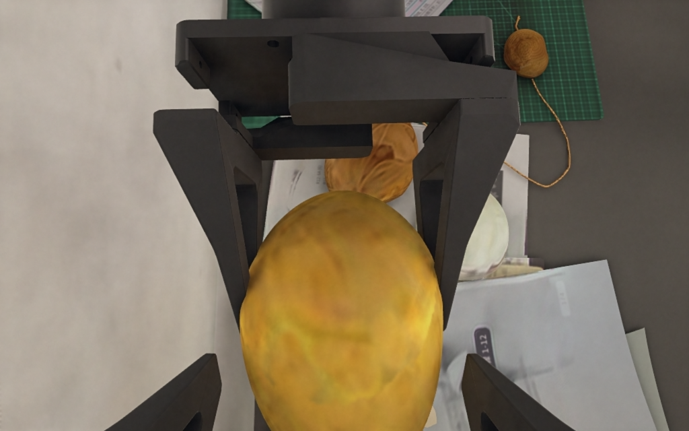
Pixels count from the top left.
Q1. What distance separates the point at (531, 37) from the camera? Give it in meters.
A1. 0.421 m.

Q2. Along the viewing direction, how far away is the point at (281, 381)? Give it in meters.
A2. 0.091 m.

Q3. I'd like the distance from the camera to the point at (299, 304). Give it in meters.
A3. 0.103 m.

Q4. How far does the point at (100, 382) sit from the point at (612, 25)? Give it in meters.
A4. 0.640 m.

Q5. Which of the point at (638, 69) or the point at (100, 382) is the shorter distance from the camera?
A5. The point at (100, 382).

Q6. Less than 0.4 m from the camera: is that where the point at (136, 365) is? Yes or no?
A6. Yes.

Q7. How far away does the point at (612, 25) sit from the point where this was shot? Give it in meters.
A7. 0.454 m.

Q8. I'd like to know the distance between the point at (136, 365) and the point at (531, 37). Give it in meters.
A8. 0.511 m.

